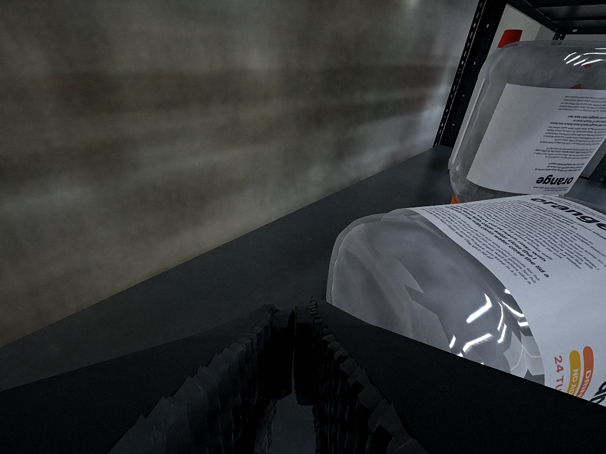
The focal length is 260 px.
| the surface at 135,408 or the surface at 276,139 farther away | the surface at 276,139 |
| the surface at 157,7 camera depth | 47.1 cm |
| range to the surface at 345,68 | 85.7 cm |
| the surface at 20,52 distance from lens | 38.6 cm |
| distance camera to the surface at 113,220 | 57.0 cm |
